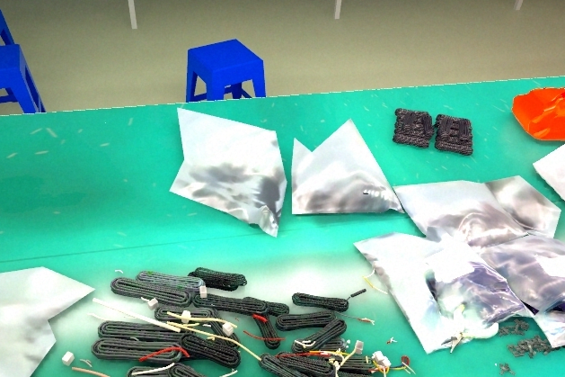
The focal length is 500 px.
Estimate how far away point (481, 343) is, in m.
1.035
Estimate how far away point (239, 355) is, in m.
0.973
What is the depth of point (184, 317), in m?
1.017
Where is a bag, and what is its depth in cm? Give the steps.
Position in the image: (542, 225)
Edges: (494, 180), (554, 230)
Apparent size = sqrt((554 - 494)^2 + (230 - 180)^2) = 78 px
Actual size: about 20.6 cm
Distance from the camera = focal length * actual size / apparent size = 500 * 20.6 / 78 = 132.1 cm
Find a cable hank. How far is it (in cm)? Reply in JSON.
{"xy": [286, 372], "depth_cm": 95.8}
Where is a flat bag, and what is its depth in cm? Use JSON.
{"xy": [428, 279], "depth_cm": 111.4}
